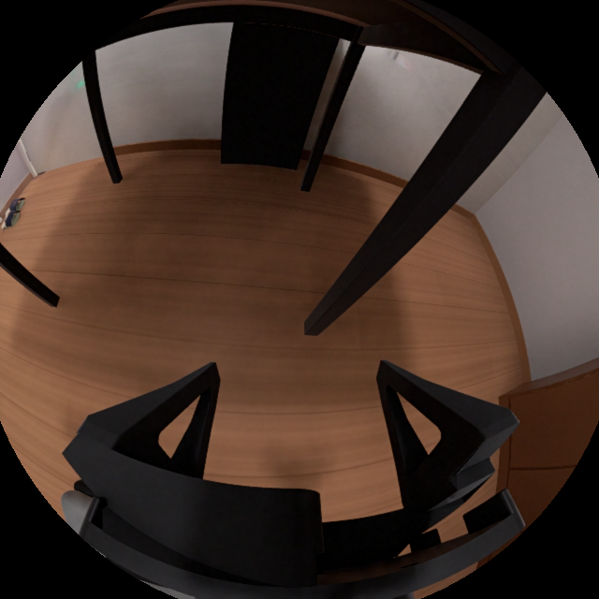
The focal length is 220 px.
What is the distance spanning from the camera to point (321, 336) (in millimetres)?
674

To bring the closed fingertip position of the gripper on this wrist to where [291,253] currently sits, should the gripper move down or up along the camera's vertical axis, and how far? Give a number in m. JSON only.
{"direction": "up", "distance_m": 0.203}

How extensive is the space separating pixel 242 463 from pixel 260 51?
1.35 m

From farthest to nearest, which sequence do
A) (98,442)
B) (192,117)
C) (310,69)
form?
(192,117) > (310,69) > (98,442)

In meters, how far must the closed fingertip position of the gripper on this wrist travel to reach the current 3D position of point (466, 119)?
0.26

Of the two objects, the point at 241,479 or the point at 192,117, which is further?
the point at 192,117

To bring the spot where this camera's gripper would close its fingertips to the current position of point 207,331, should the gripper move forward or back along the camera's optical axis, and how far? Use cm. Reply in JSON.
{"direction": "forward", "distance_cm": 48.2}

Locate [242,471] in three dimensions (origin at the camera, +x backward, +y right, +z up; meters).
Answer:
(-0.457, -0.151, -0.457)

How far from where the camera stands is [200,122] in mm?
814

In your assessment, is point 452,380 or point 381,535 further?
point 452,380

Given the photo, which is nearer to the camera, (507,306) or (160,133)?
(160,133)

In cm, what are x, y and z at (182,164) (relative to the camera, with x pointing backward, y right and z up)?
(-87.3, -59.5, 68.5)

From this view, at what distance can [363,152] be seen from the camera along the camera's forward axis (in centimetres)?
103.0

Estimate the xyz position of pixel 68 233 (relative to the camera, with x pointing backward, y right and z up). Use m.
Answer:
(-0.578, -1.033, 0.295)

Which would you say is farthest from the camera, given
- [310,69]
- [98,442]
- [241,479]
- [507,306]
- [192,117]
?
[507,306]

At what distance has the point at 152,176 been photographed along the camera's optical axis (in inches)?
31.55

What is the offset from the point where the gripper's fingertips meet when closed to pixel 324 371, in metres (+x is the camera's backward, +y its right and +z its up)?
(-0.515, 0.074, -0.172)

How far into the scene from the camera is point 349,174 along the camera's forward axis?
111.8 cm

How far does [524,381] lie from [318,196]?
1685 mm

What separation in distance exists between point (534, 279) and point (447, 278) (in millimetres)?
761

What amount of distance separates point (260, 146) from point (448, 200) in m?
0.98

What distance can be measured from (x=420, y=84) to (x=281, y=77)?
2.223 feet

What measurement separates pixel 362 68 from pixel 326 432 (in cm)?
143.1

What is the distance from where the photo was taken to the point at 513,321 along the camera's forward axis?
1.00 m

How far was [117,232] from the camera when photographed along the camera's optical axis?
2.116 feet

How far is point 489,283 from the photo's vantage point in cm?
108.1

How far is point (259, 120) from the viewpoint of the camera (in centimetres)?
74.1
